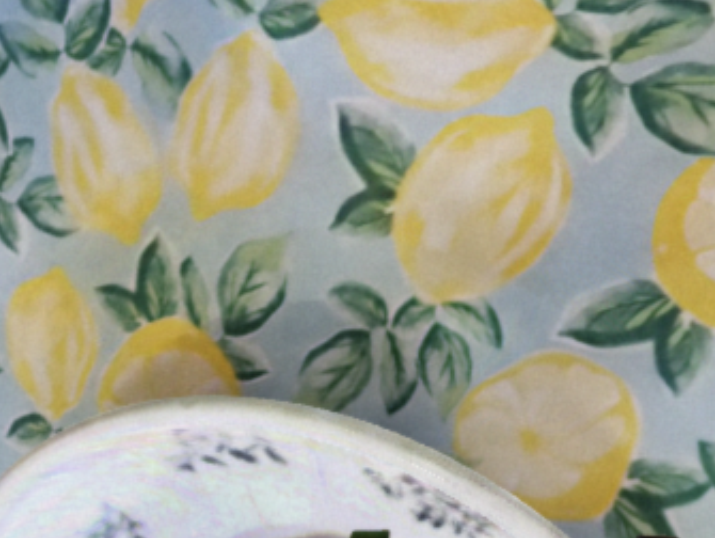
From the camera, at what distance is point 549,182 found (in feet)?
0.549

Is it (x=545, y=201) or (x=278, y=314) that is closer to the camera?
(x=545, y=201)

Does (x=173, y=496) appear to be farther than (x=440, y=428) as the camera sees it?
Yes

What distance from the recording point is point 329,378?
0.709 feet

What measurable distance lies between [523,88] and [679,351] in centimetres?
12.4

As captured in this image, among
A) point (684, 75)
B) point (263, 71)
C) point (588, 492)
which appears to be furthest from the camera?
point (263, 71)

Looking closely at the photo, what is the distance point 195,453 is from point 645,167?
222 millimetres

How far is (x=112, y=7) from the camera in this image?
0.756ft

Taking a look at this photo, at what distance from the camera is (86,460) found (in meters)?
0.194

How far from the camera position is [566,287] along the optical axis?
171 millimetres

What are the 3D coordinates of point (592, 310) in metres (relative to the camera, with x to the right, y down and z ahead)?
(0.099, 0.017, 0.169)

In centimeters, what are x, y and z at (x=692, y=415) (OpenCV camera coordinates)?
(13.8, 6.0, 16.0)

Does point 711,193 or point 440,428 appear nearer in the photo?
point 711,193

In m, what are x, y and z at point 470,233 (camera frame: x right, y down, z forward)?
(0.050, -0.015, 0.182)

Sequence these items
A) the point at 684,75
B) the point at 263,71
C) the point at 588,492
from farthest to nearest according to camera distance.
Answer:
the point at 263,71
the point at 588,492
the point at 684,75

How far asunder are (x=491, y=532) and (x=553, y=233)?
0.119 meters

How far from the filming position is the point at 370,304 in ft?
0.662

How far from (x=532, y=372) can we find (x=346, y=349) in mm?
86

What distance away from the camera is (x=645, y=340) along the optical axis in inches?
6.39

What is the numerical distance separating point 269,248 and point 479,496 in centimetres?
14.4

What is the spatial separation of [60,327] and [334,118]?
0.198 metres

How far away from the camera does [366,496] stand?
0.194 m

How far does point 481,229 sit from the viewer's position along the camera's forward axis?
0.180 meters
